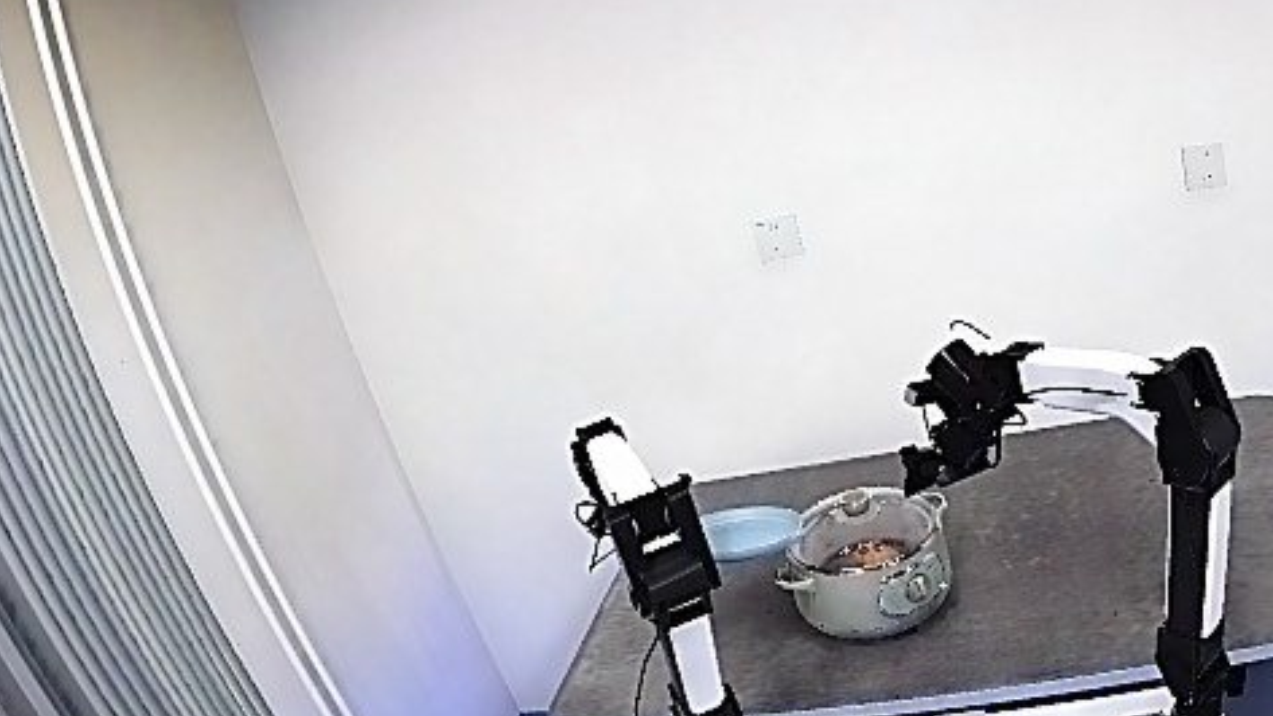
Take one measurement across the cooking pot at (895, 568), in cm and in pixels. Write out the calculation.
True size ≈ 24.0 cm
Edge pixels: (801, 610), (947, 546)
Apparent size = √((947 − 801)² + (610 − 546)²) = 159 px
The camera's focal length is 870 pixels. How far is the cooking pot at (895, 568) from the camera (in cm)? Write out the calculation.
Distance from the camera = focal length × true size / apparent size = 870 × 24.0 / 159 = 131.3 cm
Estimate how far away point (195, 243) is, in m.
1.466
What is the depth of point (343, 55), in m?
1.581
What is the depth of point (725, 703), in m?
1.014
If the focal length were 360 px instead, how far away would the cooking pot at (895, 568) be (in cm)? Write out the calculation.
Distance from the camera = focal length × true size / apparent size = 360 × 24.0 / 159 = 54.3 cm
